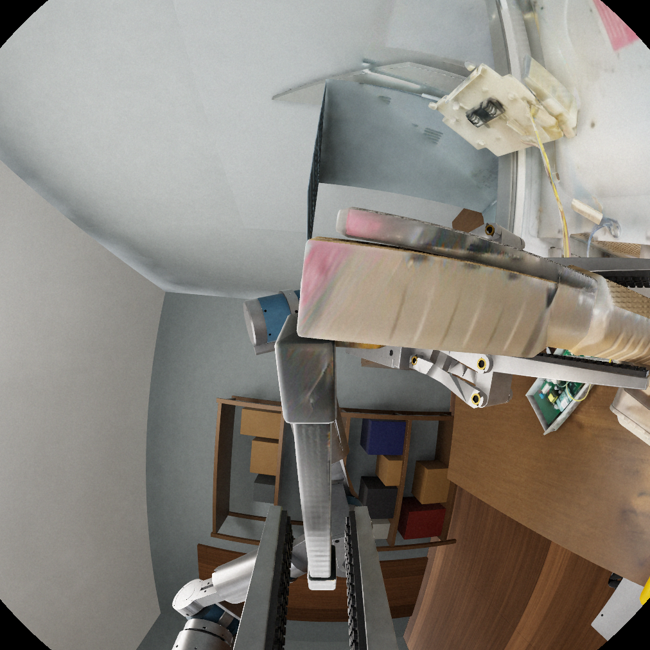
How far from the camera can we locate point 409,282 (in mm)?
57

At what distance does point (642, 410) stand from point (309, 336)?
230 mm

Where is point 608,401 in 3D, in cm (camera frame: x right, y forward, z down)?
(44.3, 29.4, 12.0)

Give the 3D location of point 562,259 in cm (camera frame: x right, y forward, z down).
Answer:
(10.5, 9.7, -2.8)

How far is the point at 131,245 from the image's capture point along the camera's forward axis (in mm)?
1383

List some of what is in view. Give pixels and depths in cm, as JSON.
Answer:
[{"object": "cream plastic plate", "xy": [473, 109], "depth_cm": 17.0}]

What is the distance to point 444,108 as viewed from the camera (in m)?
0.195

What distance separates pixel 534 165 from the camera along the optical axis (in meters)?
0.200

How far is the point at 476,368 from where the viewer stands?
136 millimetres

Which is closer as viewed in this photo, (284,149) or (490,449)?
(490,449)

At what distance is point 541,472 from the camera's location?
0.410 metres

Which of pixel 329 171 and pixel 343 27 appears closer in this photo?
pixel 343 27

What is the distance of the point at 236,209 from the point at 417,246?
1.152 meters

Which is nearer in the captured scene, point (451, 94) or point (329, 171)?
point (451, 94)

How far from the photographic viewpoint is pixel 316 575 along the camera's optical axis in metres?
0.108

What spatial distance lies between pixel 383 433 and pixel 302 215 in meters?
1.468

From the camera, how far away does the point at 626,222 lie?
0.113 m

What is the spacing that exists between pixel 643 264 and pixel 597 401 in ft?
1.437
